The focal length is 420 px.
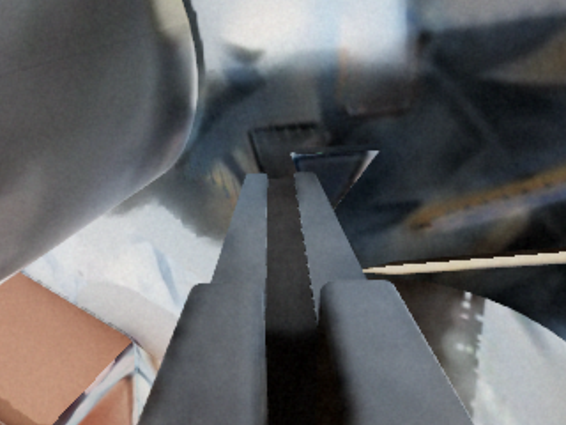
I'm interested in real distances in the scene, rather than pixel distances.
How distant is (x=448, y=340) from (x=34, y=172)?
7.9 centimetres

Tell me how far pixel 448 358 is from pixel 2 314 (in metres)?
0.18

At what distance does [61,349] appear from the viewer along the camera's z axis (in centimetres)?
16.5

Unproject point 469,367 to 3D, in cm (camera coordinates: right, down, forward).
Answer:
(3.4, 2.8, 7.8)

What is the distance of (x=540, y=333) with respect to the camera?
0.09 m

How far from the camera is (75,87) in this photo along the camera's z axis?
2.55 inches

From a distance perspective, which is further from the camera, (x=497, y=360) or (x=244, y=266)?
(x=497, y=360)

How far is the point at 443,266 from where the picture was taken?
3.62 inches

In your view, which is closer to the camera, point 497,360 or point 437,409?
point 437,409

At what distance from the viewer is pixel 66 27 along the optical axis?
0.207ft

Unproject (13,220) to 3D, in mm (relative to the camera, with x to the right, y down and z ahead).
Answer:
(-41, 1, 62)

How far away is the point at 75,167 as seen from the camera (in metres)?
0.07

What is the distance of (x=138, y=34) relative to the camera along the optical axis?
0.248 feet

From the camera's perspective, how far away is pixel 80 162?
70 mm

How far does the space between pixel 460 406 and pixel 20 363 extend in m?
0.18

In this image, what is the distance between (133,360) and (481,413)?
154mm

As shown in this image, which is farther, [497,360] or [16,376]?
[16,376]

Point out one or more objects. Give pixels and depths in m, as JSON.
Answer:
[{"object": "wooden skewer", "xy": [540, 257], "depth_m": 0.082}]
